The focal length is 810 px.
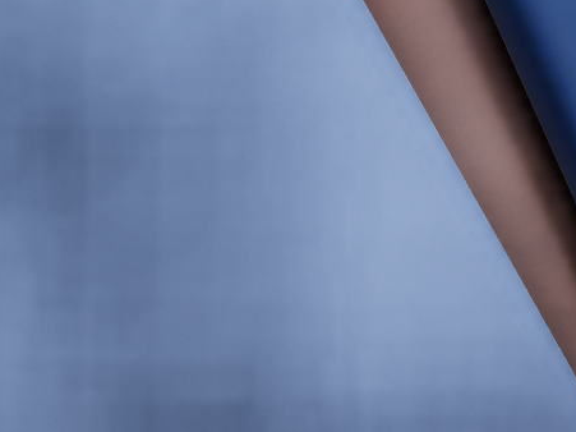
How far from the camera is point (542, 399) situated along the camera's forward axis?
3.29 inches

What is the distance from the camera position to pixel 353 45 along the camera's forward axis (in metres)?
0.076

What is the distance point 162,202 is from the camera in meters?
0.077

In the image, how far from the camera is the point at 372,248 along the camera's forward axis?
80 millimetres

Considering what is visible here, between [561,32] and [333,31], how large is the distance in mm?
22

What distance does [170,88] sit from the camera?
0.075 meters

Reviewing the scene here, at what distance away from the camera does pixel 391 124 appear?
7.8 cm

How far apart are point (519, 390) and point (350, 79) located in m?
0.036

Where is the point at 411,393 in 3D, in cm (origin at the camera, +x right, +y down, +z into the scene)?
(1.3, 1.8, 8.2)

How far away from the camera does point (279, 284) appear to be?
0.261ft

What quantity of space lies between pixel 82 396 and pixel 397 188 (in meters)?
0.038

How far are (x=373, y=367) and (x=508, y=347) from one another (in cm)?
1.4

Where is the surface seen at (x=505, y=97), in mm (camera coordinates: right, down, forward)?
(24, -13, 89)

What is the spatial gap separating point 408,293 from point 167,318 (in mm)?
24

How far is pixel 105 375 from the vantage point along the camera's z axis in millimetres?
80

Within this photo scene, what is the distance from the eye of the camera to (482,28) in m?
0.088

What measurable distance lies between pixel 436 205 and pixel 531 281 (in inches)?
0.81

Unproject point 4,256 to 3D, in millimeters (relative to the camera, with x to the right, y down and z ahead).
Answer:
(-28, 4, 77)
